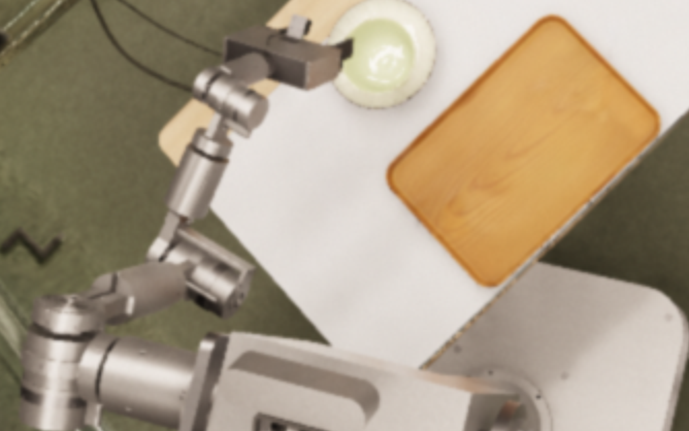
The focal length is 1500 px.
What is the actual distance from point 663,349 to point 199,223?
1.112 metres

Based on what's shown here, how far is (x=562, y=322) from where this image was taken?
2.492 meters

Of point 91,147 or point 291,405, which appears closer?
point 291,405

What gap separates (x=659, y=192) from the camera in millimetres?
2885

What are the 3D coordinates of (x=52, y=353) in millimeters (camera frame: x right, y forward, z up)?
(-343, 1784, -162)

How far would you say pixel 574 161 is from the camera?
228.1 centimetres

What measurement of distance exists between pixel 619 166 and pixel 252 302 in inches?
42.04

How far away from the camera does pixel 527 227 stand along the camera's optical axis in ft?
7.512

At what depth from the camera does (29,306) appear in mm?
3245

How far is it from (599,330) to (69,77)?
4.574 feet

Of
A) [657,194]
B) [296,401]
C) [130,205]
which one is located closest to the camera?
[296,401]

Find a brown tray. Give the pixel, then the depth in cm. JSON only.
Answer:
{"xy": [545, 108], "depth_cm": 230.4}

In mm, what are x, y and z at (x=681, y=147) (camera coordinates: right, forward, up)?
(653, 2883, 132)

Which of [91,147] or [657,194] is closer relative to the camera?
[657,194]

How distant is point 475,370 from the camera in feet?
8.282

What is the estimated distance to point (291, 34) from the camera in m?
2.218

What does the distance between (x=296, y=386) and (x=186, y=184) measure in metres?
0.654

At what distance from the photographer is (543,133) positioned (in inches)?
90.56

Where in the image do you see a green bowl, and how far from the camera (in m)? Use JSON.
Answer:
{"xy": [380, 56], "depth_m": 2.376}
